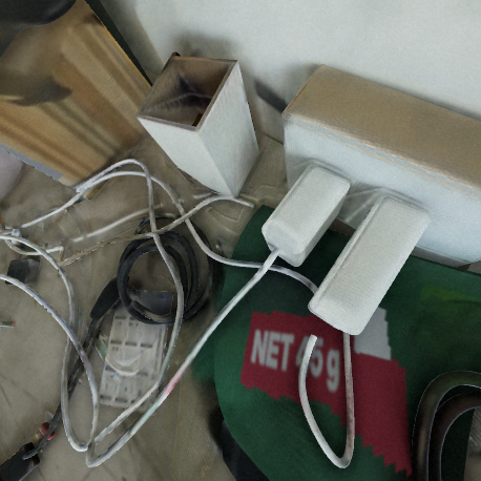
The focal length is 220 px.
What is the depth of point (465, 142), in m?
0.086
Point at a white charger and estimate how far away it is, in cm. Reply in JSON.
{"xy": [359, 295], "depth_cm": 9.4}
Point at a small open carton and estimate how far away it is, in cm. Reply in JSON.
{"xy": [196, 137], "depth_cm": 12.4}
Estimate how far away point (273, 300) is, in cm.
15.0
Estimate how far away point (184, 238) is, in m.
0.175
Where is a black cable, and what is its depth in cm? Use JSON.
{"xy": [130, 252], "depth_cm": 18.0}
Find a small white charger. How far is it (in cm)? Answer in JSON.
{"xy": [304, 207], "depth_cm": 11.3}
